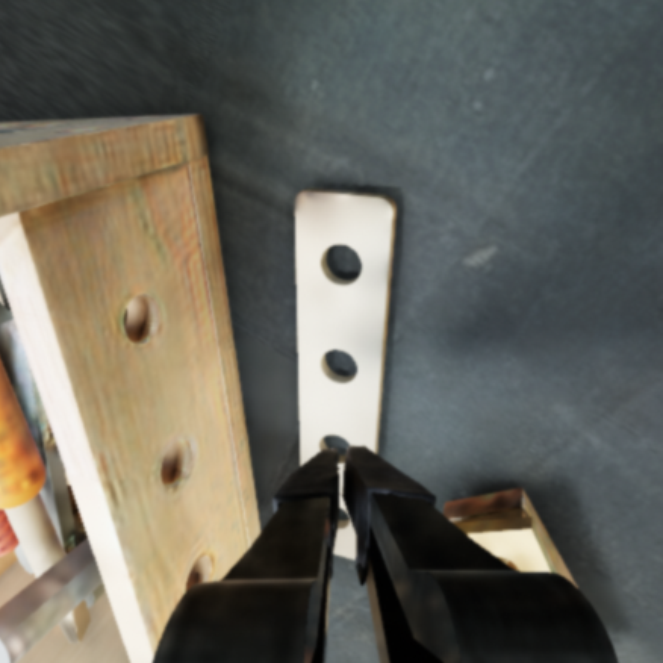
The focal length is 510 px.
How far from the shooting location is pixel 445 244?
149 millimetres

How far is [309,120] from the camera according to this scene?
5.75 inches

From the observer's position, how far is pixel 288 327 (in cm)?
18.0

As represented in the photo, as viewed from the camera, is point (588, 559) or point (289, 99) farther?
point (588, 559)

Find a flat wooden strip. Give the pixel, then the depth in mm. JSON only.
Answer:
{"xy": [354, 400], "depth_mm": 177}

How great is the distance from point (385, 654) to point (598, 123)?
0.13 metres

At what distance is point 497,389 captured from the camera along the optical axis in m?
0.16

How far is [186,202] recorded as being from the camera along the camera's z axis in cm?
15.2

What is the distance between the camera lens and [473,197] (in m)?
0.14

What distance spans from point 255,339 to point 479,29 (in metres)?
0.12

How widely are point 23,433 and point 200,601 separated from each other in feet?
0.40

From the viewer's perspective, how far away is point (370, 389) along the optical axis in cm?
17.3

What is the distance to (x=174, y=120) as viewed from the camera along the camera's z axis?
0.14 m

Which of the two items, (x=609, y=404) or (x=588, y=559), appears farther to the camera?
(x=588, y=559)

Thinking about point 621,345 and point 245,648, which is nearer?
point 245,648

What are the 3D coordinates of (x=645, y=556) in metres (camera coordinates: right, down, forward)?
(0.105, 0.075, 0.172)

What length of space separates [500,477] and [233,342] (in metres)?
0.11

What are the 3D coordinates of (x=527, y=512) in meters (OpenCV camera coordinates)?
(0.065, 0.060, 0.170)
